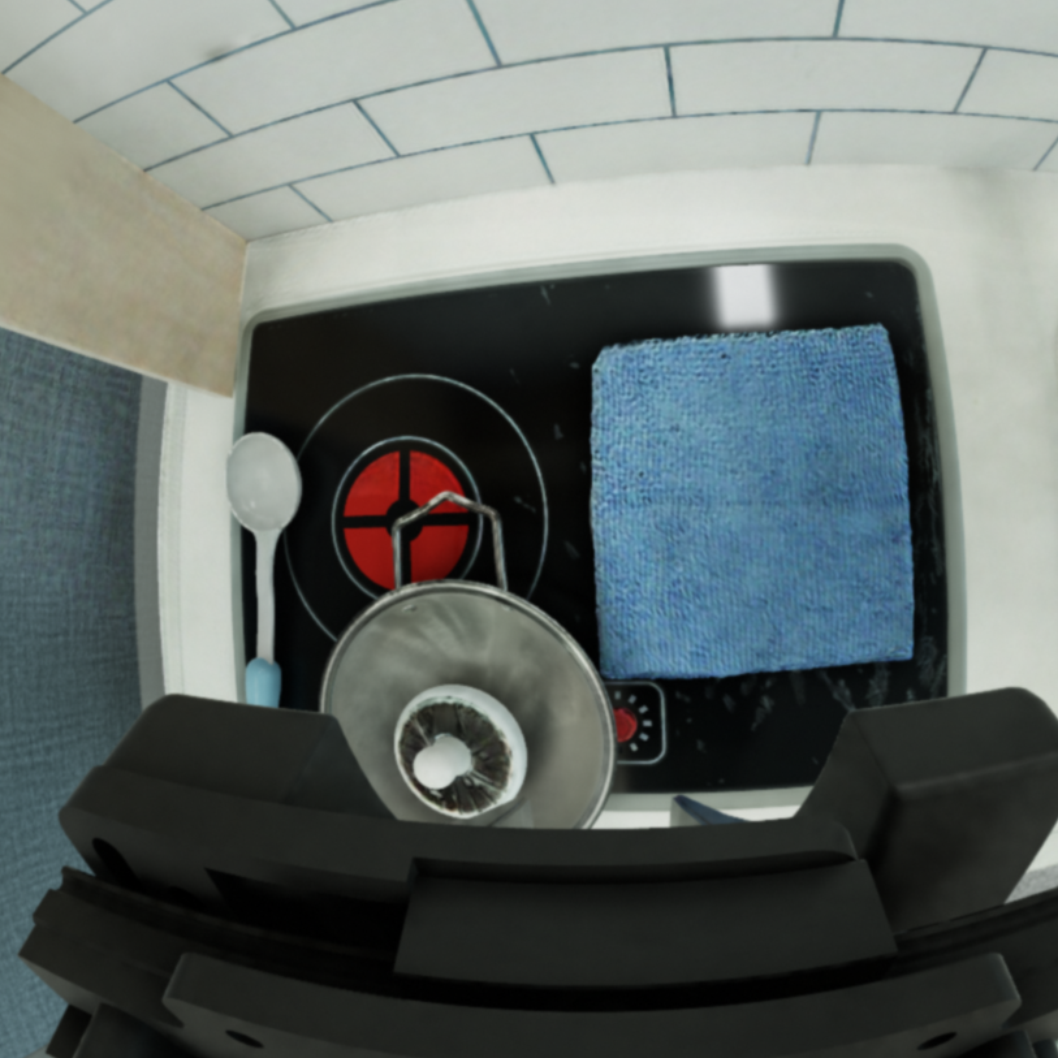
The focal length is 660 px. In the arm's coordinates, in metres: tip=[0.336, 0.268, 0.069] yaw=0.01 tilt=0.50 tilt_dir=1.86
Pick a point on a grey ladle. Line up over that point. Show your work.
Grey ladle: pixel (268, 486)
Spot straight below the gripper: (629, 737)
Gap right in the picture ~ -0.141 m
Gap up in the picture ~ 0.087 m
Picture right, in the arm's axes = (cos(yaw), sin(yaw)) = (cos(0.01), sin(0.01)) = (1.000, 0.010)
Picture up, in the arm's axes = (-sin(yaw), cos(yaw)) = (-0.010, 1.000)
Move = gap right * picture right + gap up * picture up = -0.141 * (1.000, 0.010) + 0.087 * (-0.010, 1.000) = (-0.142, 0.086) m
Target = tip + move = (0.336, 0.268) + (-0.142, 0.086) = (0.194, 0.354) m
Length of the move = sqrt((-0.142)**2 + 0.086**2) = 0.166 m
Already lined up (within 0.02 m)? 0.166 >= 0.02, so no
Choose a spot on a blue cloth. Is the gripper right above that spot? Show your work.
Blue cloth: pixel (746, 506)
Spot straight below the gripper: (629, 737)
Gap right in the picture ~ 0.039 m
Gap up in the picture ~ 0.077 m
Picture right, in the arm's axes = (cos(yaw), sin(yaw)) = (cos(0.01), sin(0.01)) = (1.000, 0.010)
Picture up, in the arm's axes = (-sin(yaw), cos(yaw)) = (-0.010, 1.000)
Move = gap right * picture right + gap up * picture up = 0.039 * (1.000, 0.010) + 0.077 * (-0.010, 1.000) = (0.038, 0.077) m
Target = tip + move = (0.336, 0.268) + (0.038, 0.077) = (0.374, 0.345) m
Length of the move = sqrt(0.038**2 + 0.077**2) = 0.086 m
Lined up (within 0.02 m)? 0.086 >= 0.02, so no
